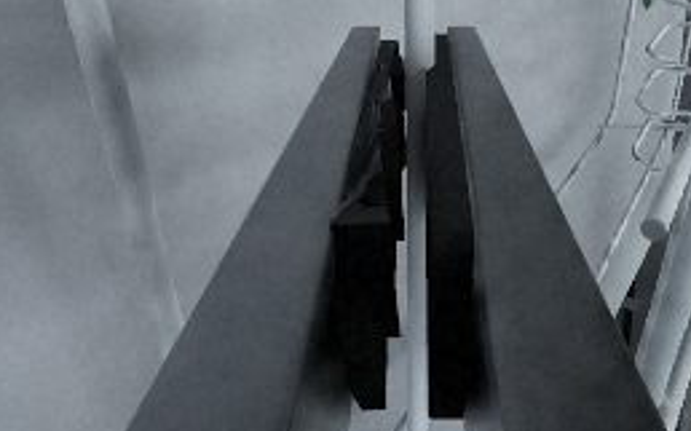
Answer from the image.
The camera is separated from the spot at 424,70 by 6.5cm.
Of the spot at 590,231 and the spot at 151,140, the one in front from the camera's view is the spot at 151,140.
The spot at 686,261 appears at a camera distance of 5.9cm.
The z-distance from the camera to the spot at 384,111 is 5.6cm.
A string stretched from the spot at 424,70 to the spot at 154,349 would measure 11.8cm.
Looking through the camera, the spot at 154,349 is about 15.7cm away.
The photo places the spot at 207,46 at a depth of 15.0cm.
